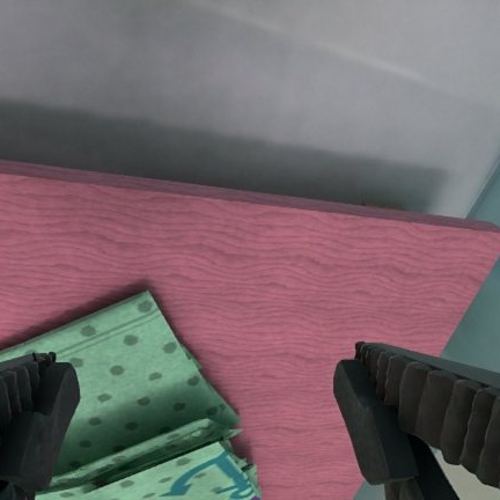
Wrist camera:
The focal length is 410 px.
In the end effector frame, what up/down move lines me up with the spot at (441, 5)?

up 13.4 centimetres

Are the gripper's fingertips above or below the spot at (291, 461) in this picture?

above

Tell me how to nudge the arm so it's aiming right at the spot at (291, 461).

right 7.4 centimetres, down 23.2 centimetres

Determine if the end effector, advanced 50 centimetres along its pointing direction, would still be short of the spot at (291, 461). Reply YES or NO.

NO

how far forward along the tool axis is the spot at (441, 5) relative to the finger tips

23.7 centimetres

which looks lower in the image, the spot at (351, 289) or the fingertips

the fingertips

